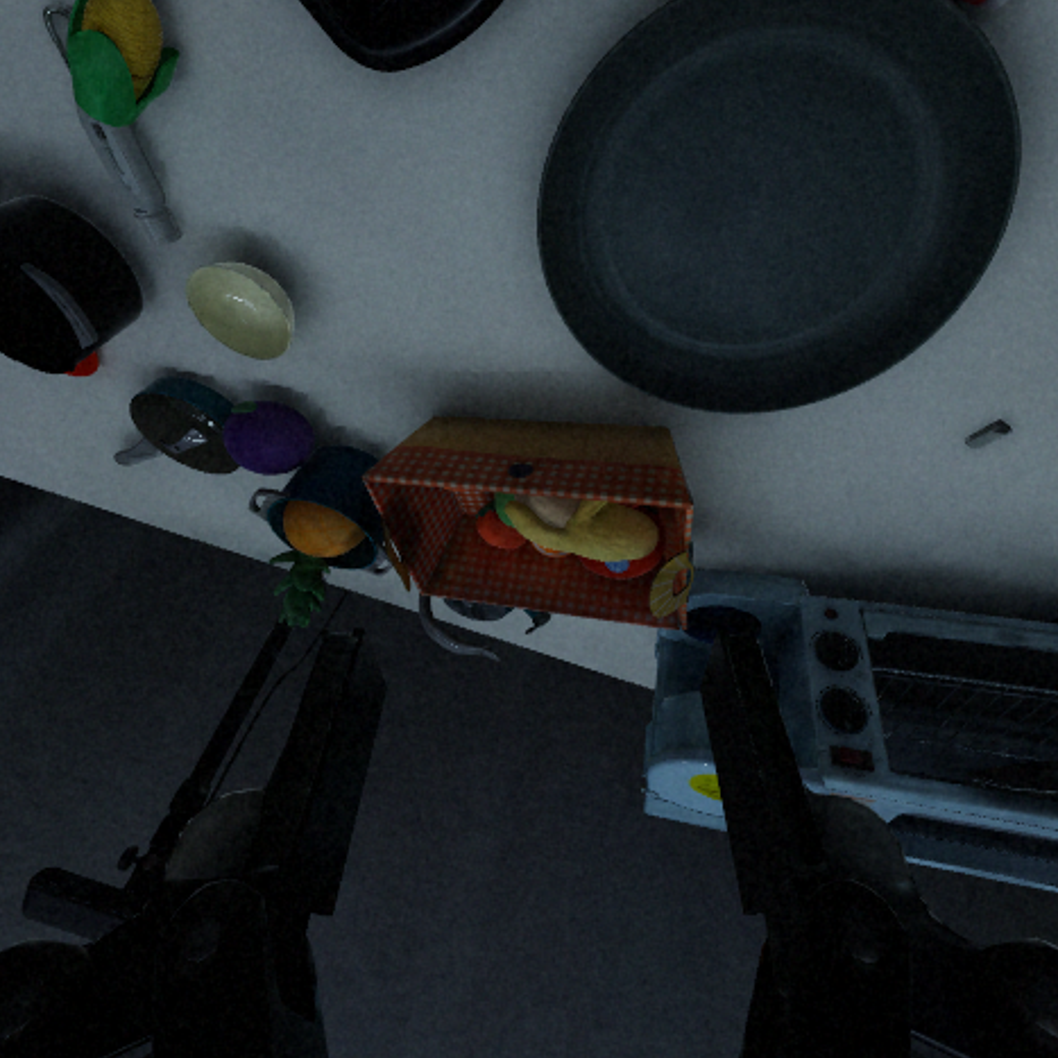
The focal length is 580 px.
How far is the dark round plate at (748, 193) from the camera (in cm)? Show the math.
Physical size ≈ 24.5 cm
Opposite edges: (627, 33), (931, 337)
Apparent size = sqrt((931 - 627)^2 + (337 - 33)^2) = 430 px
Depth = focal length * physical size / apparent size = 580 * 24.5 / 430 = 33.0 cm
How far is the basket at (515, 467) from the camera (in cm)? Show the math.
Physical size ≈ 26.1 cm
Opposite edges: (378, 513), (690, 529)
Apparent size = sqrt((690 - 378)^2 + (529 - 513)^2) = 312 px
Depth = focal length * physical size / apparent size = 580 * 26.1 / 312 = 48.5 cm
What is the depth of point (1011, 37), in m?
0.273
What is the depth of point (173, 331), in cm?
52.5
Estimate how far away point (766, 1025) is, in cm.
7.9
